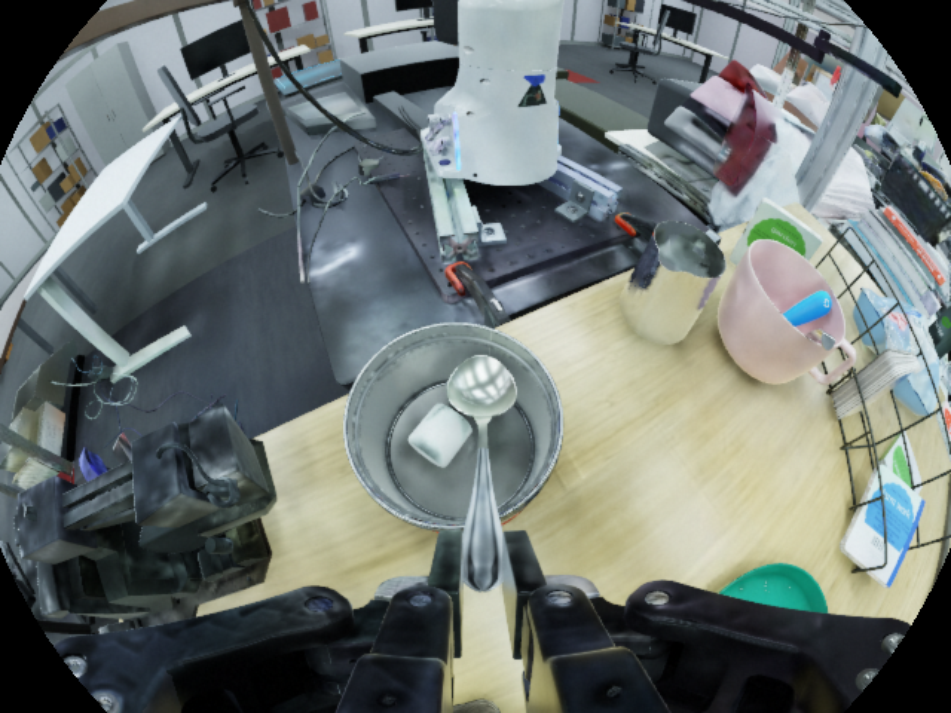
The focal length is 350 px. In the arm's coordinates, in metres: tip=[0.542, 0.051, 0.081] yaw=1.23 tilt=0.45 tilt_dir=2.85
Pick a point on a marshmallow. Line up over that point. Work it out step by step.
Marshmallow: at (431, 432)
Spot straight below the gripper: (483, 551)
Gap right in the image ≈ -0.029 m
Gap up in the image ≈ 0.068 m
Image right, in the arm's axes = (cos(yaw), sin(yaw)) = (cos(1.23), sin(1.23)) = (0.334, 0.942)
Image up, in the arm's axes = (-sin(yaw), cos(yaw)) = (-0.942, 0.334)
Move = gap right · image right + gap up · image up = -0.029 · (0.334, 0.942) + 0.068 · (-0.942, 0.334) = (-0.074, -0.005) m
Target = tip + move = (0.542, 0.051) + (-0.074, -0.005) = (0.468, 0.046) m
Distance to move = √((-0.074)² + (-0.005)²) = 0.074 m
Lined up before the move (within 0.02 m)? 0.074 ≥ 0.02, so no
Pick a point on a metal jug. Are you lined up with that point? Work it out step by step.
Metal jug: at (687, 254)
Spot straight below the gripper: (483, 551)
Gap right in the image ≈ 0.193 m
Gap up in the image ≈ 0.229 m
Image right, in the arm's axes = (cos(yaw), sin(yaw)) = (cos(1.23), sin(1.23)) = (0.334, 0.942)
Image up, in the arm's axes = (-sin(yaw), cos(yaw)) = (-0.942, 0.334)
Move = gap right · image right + gap up · image up = 0.193 · (0.334, 0.942) + 0.229 · (-0.942, 0.334) = (-0.151, 0.258) m
Target = tip + move = (0.542, 0.051) + (-0.151, 0.258) = (0.391, 0.309) m
Distance to move = √((-0.151)² + 0.258²) = 0.299 m
Lined up (within 0.02 m)? 0.299 ≥ 0.02, so no
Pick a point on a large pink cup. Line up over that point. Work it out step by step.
Large pink cup: at (758, 348)
Spot straight below the gripper: (483, 551)
Gap right in the image ≈ 0.234 m
Gap up in the image ≈ 0.129 m
Image right, in the arm's axes = (cos(yaw), sin(yaw)) = (cos(1.23), sin(1.23)) = (0.334, 0.942)
Image up, in the arm's axes = (-sin(yaw), cos(yaw)) = (-0.942, 0.334)
Move = gap right · image right + gap up · image up = 0.234 · (0.334, 0.942) + 0.129 · (-0.942, 0.334) = (-0.043, 0.264) m
Target = tip + move = (0.542, 0.051) + (-0.043, 0.264) = (0.499, 0.315) m
Distance to move = √((-0.043)² + 0.264²) = 0.267 m
Lined up before the move (within 0.02 m)? 0.267 ≥ 0.02, so no
